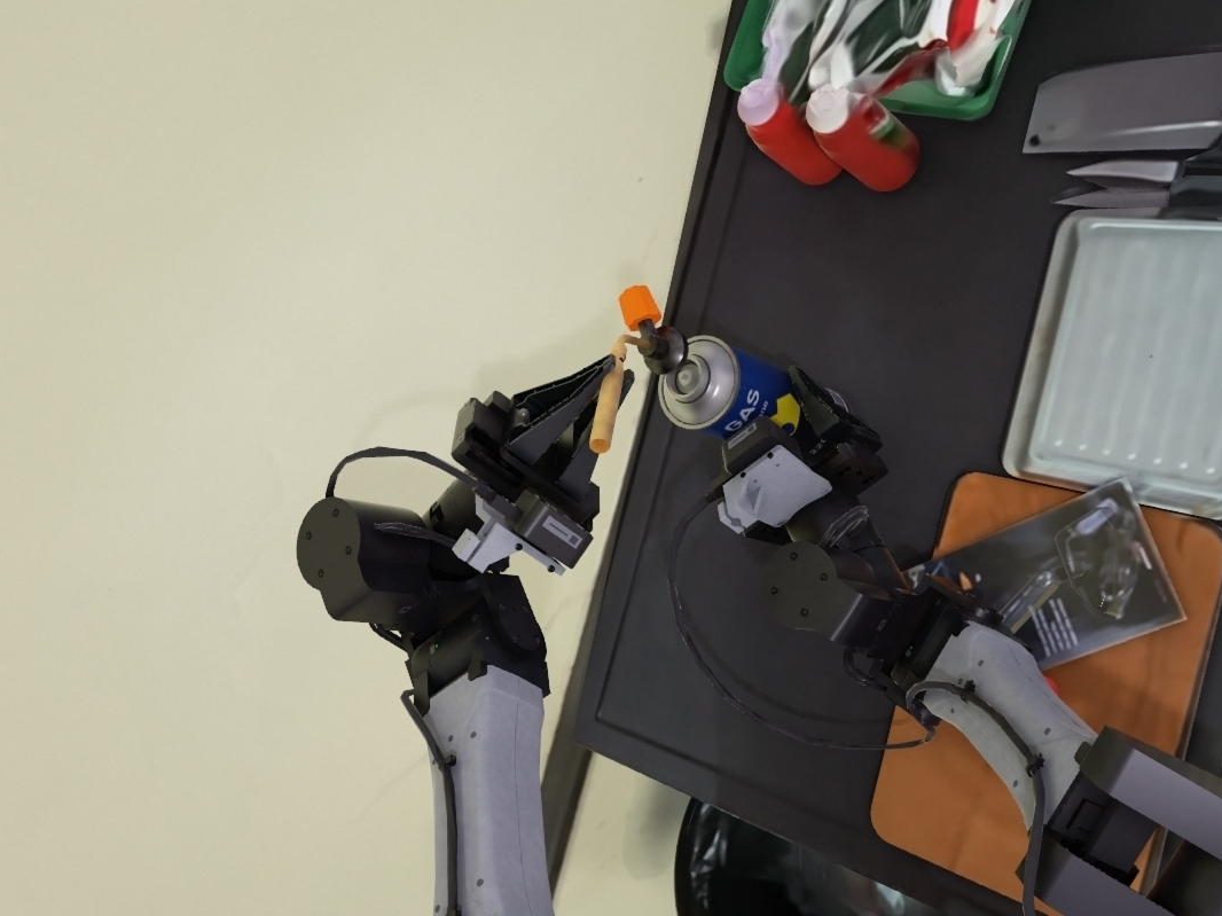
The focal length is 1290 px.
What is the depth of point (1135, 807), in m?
0.624
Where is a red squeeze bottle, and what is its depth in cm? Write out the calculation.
Pixel: (887, 159)
Opposite edges: (839, 164), (884, 107)
Span in pixels = √((884 − 839)² + (164 − 107)²) = 73 px
Actual span ≈ 5.4 cm
Distance from the camera = focal length × actual span ÷ span in pixels = 1290 × 5.4 ÷ 73 = 95.4 cm
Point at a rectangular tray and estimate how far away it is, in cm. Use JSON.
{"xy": [1189, 274], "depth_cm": 90.2}
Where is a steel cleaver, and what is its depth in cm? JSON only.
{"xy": [1110, 100], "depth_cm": 95.3}
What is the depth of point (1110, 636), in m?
0.880
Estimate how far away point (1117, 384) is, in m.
0.919
